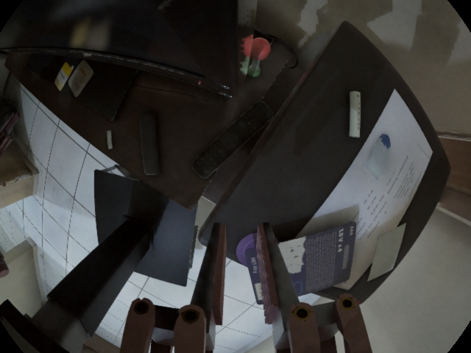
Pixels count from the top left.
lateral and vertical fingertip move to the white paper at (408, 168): right: 20 cm and up: 3 cm
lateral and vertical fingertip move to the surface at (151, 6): left: 5 cm and up: 15 cm
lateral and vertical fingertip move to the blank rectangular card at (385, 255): right: 20 cm and down: 9 cm
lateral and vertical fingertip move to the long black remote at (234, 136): left: 1 cm and up: 2 cm
